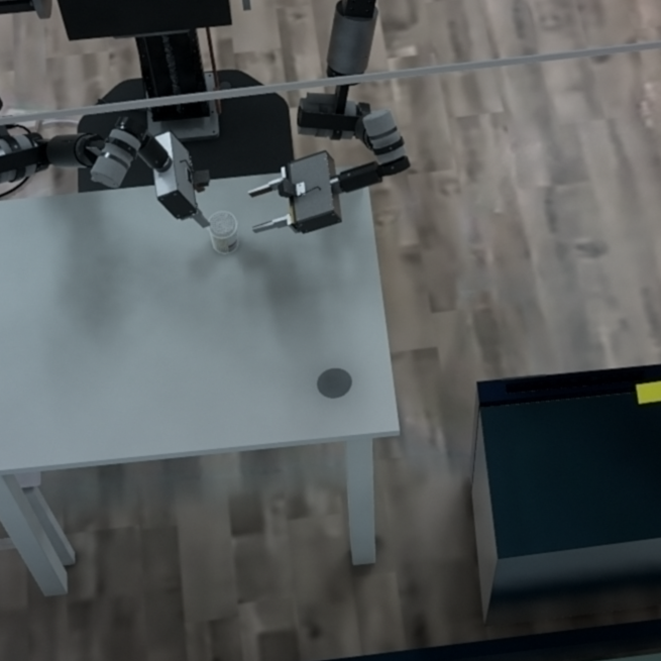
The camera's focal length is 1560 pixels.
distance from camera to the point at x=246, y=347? Around 9.9ft.
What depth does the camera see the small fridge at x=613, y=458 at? Around 10.5ft.
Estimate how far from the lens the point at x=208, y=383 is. Around 9.8ft.
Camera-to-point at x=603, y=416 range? Around 10.6ft.
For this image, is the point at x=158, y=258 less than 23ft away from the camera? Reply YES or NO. YES.
